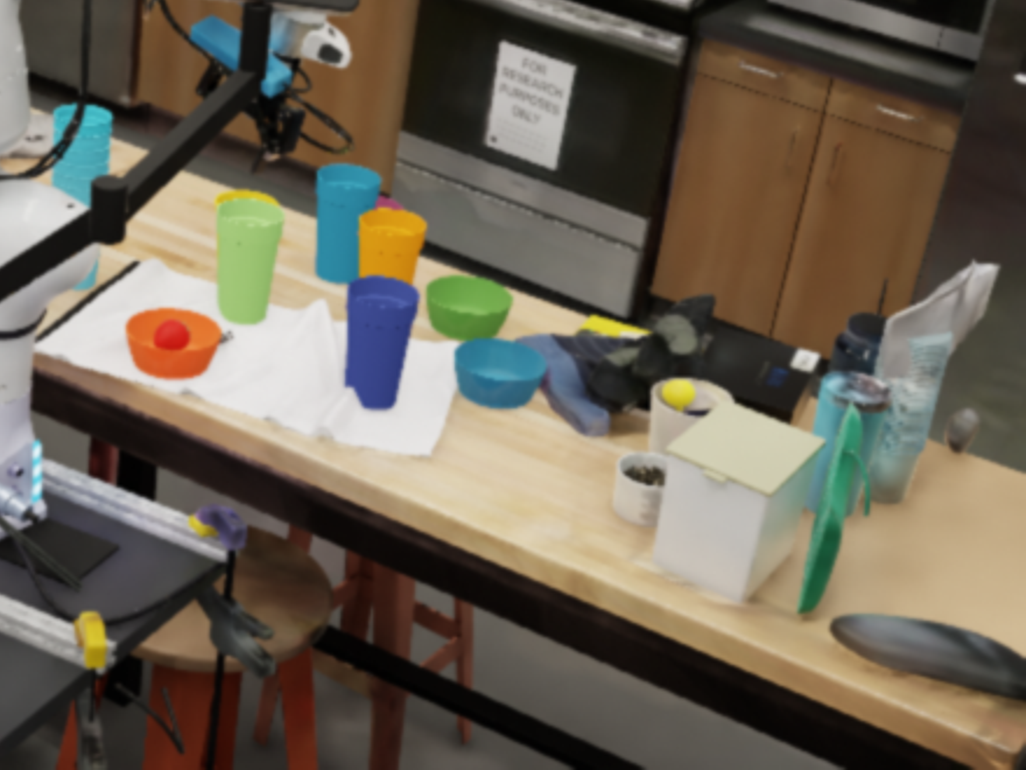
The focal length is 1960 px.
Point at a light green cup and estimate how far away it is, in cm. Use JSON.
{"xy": [239, 232], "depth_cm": 252.5}
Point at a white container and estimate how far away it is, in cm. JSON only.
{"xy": [728, 528], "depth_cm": 212.0}
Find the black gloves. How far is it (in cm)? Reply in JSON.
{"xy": [654, 365], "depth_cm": 246.5}
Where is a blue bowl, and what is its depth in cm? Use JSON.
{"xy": [481, 367], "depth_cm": 255.2}
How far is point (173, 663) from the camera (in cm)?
247.9
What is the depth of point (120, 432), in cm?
248.9
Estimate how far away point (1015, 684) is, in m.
2.025
